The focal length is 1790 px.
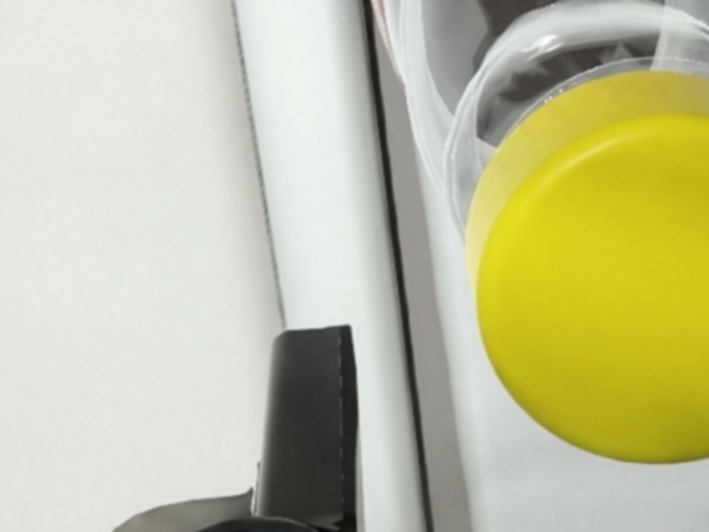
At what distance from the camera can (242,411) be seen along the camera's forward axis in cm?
44.4

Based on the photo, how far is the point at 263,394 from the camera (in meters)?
0.443

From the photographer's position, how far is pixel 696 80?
0.188 m

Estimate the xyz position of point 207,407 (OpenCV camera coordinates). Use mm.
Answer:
(-36, 35, 442)

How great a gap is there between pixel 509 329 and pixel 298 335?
0.109ft

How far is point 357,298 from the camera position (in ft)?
1.452

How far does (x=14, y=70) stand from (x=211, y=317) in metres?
0.076

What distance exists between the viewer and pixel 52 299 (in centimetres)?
42.9

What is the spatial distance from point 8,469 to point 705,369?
0.956 ft

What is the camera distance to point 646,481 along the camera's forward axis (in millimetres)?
468

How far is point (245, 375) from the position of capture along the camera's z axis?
0.440 metres

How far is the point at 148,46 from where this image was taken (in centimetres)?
40.9

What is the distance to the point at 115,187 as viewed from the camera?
42.0 centimetres

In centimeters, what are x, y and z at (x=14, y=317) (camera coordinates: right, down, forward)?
(-8.1, 1.2, 43.1)

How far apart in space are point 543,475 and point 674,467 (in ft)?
0.113

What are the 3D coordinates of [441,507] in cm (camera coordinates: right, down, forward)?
(2.3, 6.5, 48.1)

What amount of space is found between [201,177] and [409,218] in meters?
0.059
